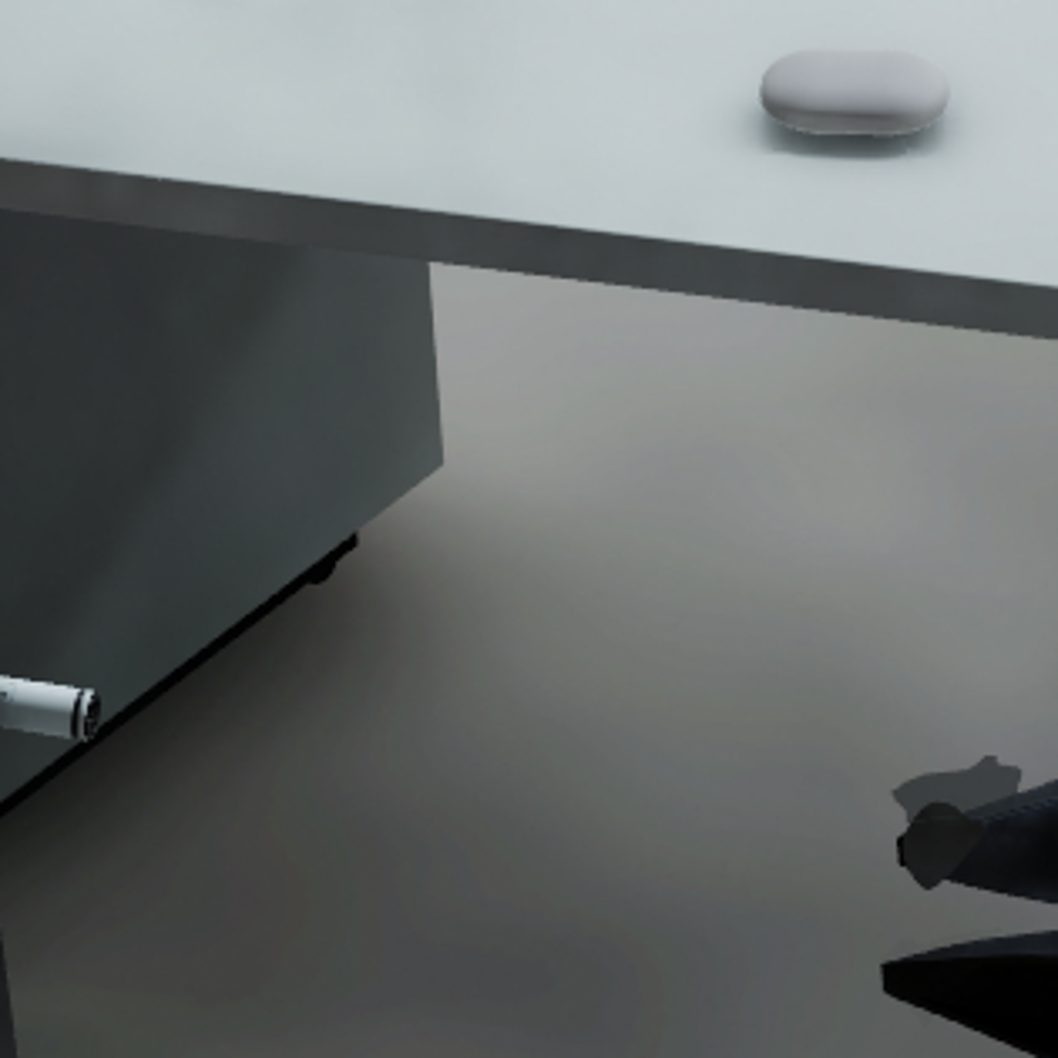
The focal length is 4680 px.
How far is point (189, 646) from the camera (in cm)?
278.0
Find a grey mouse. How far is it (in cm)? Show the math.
Position in the image: (817, 89)
Endpoints: (759, 90), (950, 90)
Size in pixels = 950 - 759 = 191 px
Real size: about 7.5 cm
Depth = focal length * real size / size in pixels = 4680 * 7.5 / 191 = 183.8 cm
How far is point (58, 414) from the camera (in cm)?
260.2
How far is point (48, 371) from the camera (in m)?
2.582
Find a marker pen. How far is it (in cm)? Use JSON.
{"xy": [82, 723], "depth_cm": 144.8}
